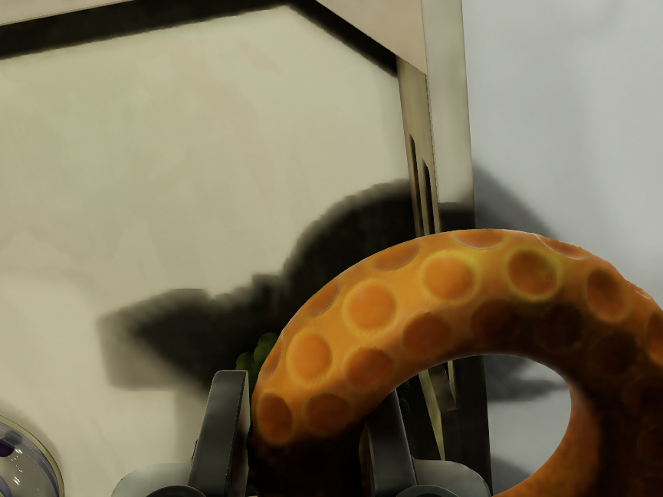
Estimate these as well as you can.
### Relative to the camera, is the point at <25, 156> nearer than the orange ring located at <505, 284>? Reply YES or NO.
NO

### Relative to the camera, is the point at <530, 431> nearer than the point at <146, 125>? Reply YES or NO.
NO

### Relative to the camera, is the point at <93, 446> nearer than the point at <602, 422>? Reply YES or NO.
NO

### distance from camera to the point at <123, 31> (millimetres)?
179 millimetres

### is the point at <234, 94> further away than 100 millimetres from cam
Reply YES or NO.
YES

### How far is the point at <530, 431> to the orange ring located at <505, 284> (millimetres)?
181 millimetres

